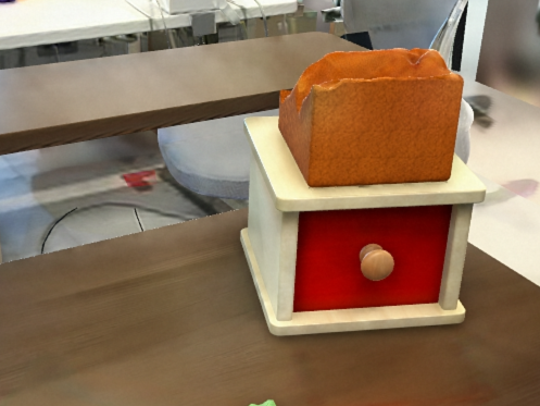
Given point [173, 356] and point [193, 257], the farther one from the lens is point [193, 257].
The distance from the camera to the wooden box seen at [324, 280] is 632 millimetres.
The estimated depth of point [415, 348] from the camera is 621 millimetres.
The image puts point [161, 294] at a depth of 672 millimetres.
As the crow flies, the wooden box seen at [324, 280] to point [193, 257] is 138 millimetres.
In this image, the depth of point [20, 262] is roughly 705 millimetres.
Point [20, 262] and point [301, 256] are 238 millimetres apart.
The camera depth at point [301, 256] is 619 millimetres.
